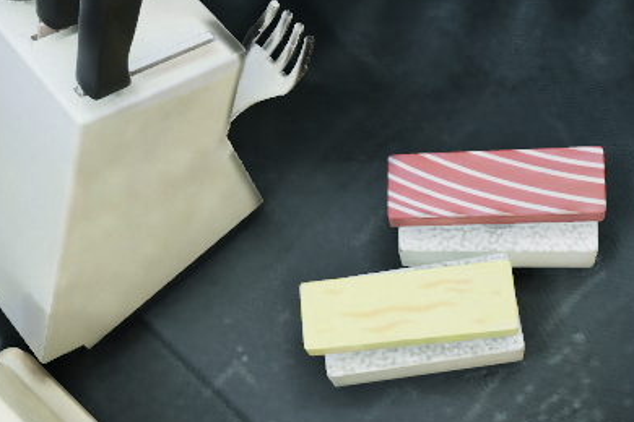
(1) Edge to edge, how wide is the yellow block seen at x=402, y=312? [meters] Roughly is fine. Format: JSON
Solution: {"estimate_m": 0.03}
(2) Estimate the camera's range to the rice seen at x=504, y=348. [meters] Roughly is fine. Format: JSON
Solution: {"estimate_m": 0.39}
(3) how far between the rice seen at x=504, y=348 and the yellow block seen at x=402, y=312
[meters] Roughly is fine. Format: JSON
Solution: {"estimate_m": 0.04}
